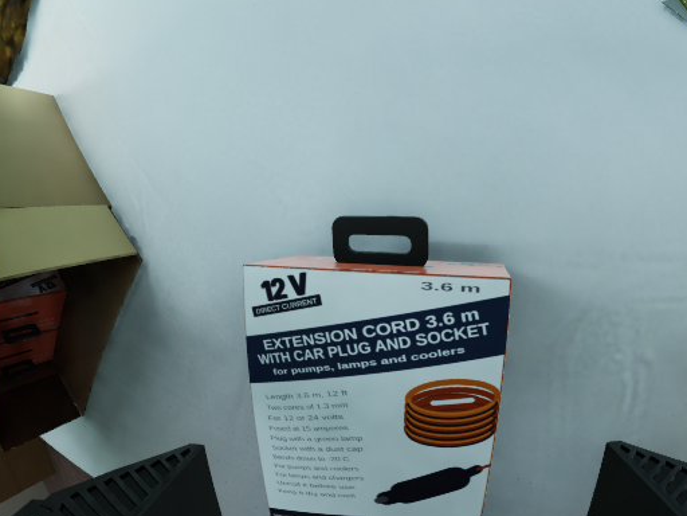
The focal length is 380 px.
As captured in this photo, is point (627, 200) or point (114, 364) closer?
point (627, 200)

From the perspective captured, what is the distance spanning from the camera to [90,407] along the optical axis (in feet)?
0.967

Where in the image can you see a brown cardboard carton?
(43, 167)

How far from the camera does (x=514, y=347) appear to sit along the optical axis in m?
0.157

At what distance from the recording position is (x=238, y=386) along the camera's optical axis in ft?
0.709

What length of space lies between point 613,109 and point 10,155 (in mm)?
374

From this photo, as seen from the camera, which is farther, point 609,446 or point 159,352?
point 159,352

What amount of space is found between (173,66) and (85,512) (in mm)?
255

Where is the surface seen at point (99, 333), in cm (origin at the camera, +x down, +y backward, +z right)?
(6.0, -26.5, -20.5)

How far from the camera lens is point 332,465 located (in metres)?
0.139

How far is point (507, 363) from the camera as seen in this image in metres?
0.159

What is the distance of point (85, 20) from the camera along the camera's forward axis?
0.891 ft

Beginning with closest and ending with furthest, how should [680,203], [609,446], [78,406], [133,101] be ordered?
[609,446]
[680,203]
[133,101]
[78,406]

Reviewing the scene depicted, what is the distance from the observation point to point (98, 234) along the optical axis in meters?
0.216

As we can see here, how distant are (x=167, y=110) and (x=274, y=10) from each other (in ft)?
0.316

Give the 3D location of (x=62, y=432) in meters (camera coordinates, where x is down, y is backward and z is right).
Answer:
(0.204, -0.337, -0.353)

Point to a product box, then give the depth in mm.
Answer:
(384, 477), 131 mm

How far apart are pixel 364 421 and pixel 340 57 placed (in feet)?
0.564

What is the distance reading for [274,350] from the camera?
144 millimetres
